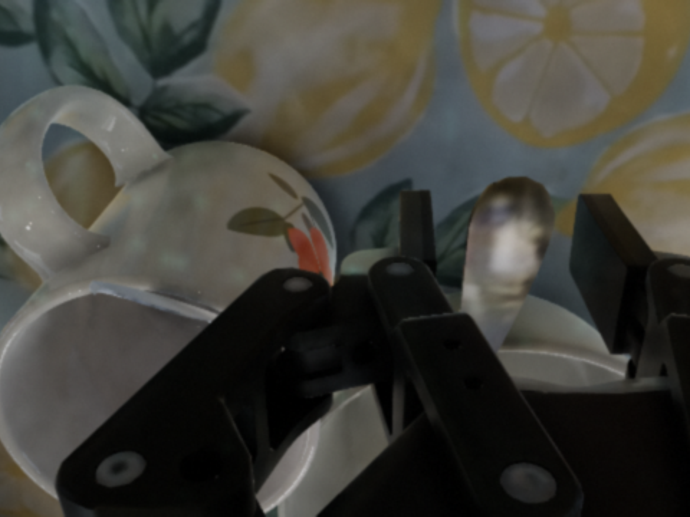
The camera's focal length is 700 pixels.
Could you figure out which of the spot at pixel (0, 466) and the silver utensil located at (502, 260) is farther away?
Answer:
The spot at pixel (0, 466), by depth.
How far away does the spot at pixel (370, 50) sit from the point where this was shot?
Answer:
It's about 22.5cm away.
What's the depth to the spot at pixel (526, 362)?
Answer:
Depth: 27.5cm.
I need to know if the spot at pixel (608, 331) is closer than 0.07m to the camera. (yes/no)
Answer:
no
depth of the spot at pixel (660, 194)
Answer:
24.4cm.
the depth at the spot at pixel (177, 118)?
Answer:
Roughly 24.2cm.
